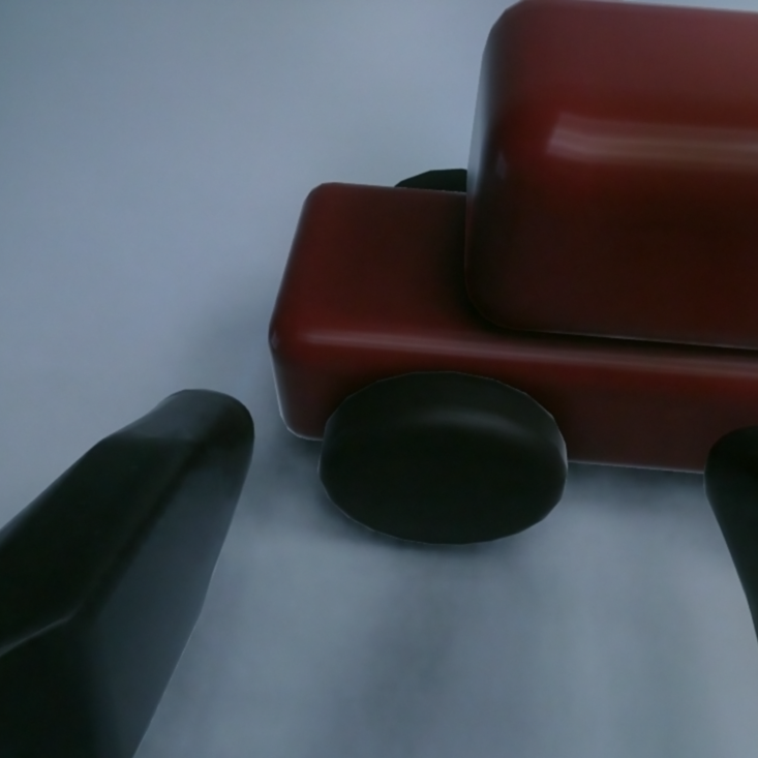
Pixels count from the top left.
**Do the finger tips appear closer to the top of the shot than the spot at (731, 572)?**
Yes.

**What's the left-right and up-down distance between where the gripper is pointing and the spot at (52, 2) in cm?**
Translate 18.0 cm left and 5.8 cm up.

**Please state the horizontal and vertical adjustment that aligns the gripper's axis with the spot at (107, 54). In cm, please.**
You'd go 14.1 cm left and 4.0 cm up.

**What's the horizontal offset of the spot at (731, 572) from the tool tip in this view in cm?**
Roughly 5.7 cm right.

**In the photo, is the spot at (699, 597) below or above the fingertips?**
In the photo, the spot at (699, 597) is below the fingertips.

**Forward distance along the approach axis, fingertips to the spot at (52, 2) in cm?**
24.5 cm in the pointing direction.

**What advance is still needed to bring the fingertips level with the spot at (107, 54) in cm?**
Something like 20.5 cm.

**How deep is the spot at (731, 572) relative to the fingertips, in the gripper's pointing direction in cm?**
1.5 cm or so.

